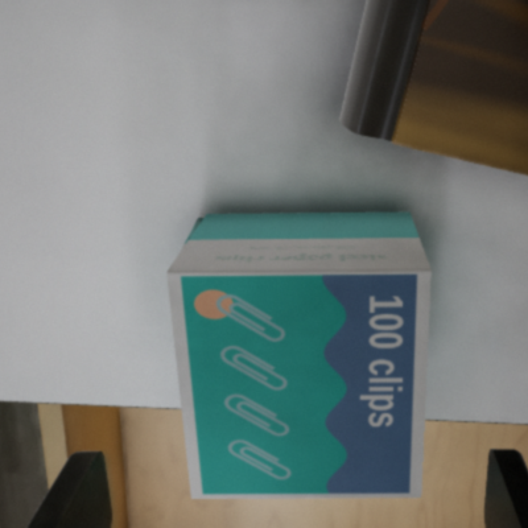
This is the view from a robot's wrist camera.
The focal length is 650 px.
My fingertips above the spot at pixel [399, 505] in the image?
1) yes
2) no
1
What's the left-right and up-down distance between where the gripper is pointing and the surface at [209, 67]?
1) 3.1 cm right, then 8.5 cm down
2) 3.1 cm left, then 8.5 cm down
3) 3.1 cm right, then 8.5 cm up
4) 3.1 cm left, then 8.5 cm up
4
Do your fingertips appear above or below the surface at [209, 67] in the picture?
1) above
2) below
2
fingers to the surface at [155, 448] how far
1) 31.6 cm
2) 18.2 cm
1
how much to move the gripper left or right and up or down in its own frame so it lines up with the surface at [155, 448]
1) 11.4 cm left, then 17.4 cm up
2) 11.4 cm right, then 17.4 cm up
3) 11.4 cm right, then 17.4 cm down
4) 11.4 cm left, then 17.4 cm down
4
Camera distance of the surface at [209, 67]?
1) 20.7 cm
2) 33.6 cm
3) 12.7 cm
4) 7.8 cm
1
